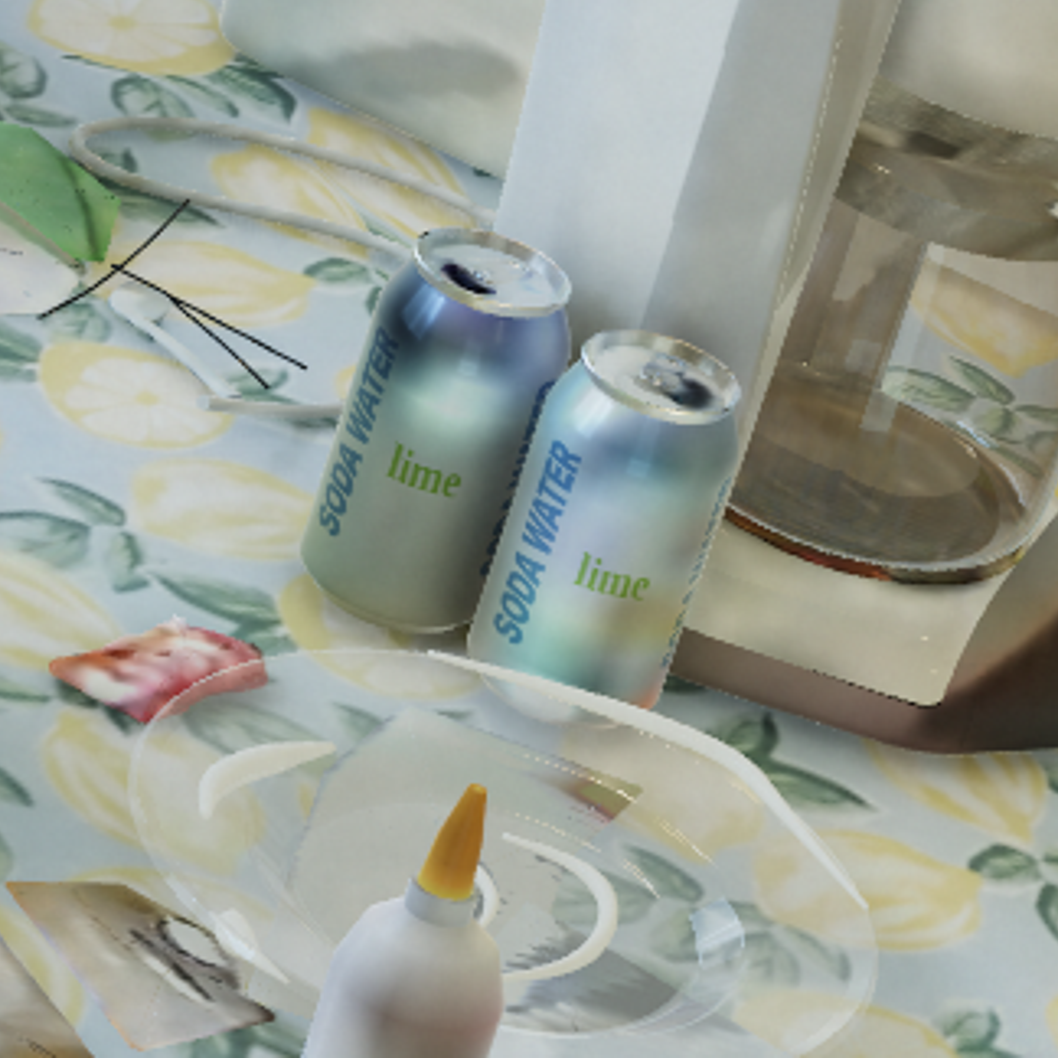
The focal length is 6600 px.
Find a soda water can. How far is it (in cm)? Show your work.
Location: (560, 595)
Edge pixels: (519, 482), (711, 544)
Apparent span = √((711 - 519)² + (544 - 482)²) = 202 px
True span ≈ 6.5 cm
Distance from the camera = focal length × true span / apparent span = 6600 × 6.5 / 202 = 212.4 cm
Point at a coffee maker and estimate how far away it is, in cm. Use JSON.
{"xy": [687, 148], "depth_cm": 213.4}
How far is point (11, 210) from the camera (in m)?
2.333
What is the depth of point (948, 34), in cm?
212.8
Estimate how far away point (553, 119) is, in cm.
217.7
